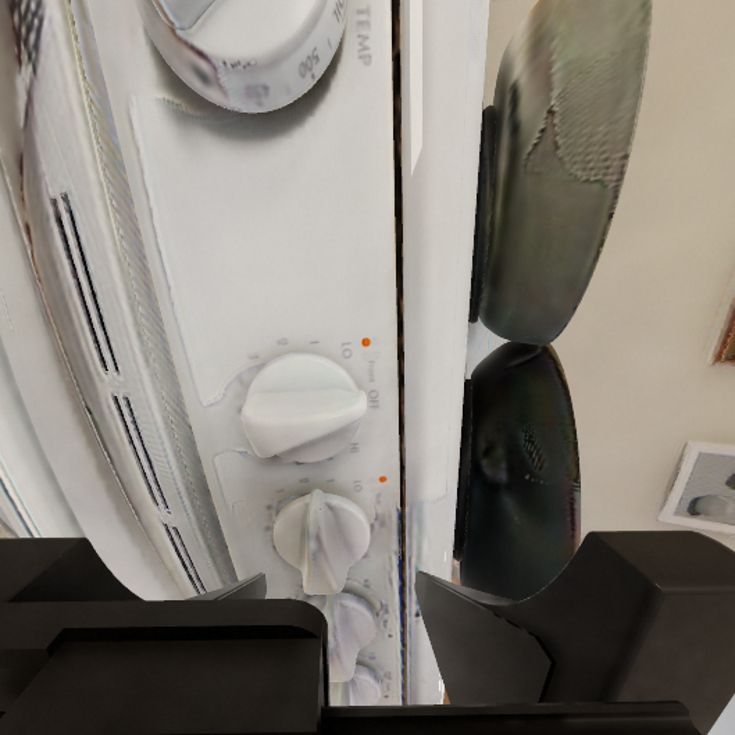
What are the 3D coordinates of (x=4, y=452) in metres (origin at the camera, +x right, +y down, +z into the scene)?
(-0.132, 0.033, 0.084)

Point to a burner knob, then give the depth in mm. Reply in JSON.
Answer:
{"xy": [291, 418], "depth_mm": 98}

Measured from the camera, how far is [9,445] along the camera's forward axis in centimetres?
8.5

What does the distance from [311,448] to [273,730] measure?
100mm

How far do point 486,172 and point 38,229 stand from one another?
231 mm

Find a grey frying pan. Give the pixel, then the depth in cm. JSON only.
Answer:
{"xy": [574, 52], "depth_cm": 14.5}

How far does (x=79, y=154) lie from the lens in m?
0.113

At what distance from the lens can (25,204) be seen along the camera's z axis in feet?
0.423

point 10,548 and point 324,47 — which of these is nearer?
point 10,548

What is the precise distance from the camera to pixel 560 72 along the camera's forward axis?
0.147m

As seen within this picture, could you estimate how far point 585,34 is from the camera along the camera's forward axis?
144mm

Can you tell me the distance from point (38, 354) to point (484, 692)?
0.876 ft

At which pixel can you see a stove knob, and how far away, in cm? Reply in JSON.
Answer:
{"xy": [318, 552], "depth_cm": 11.0}

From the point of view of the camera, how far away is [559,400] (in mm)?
193

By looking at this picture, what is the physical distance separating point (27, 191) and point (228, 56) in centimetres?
13.2

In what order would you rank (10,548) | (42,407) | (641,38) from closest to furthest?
(10,548)
(641,38)
(42,407)

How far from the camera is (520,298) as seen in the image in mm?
184

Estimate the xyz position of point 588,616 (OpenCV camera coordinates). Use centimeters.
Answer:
(3.6, 4.3, 4.6)

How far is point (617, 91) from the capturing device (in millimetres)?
137

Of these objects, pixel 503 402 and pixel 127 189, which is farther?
pixel 503 402
